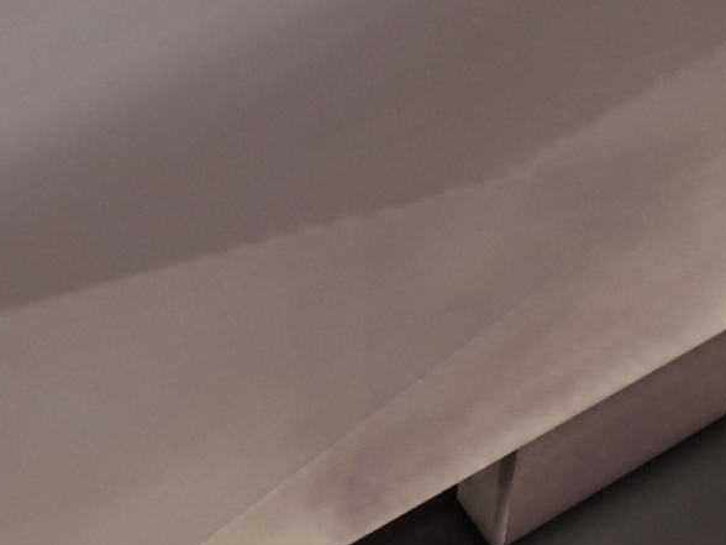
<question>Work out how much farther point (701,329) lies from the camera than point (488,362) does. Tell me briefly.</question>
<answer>How much farther point (701,329) is than point (488,362) from the camera: 0.100 m.</answer>
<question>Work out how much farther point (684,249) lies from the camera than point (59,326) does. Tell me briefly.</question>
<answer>How much farther point (684,249) is than point (59,326) from the camera: 0.193 m.</answer>
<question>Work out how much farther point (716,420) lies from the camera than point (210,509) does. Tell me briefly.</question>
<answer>How much farther point (716,420) is than point (210,509) from the camera: 0.262 m.</answer>
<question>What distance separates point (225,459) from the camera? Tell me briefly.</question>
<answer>Point (225,459) is at a depth of 0.532 m.</answer>
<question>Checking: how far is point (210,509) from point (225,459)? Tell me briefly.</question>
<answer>The vector from point (210,509) to point (225,459) has a length of 0.033 m.</answer>
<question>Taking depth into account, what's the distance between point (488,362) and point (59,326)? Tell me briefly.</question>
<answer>The distance separating point (488,362) and point (59,326) is roughly 0.206 m.</answer>
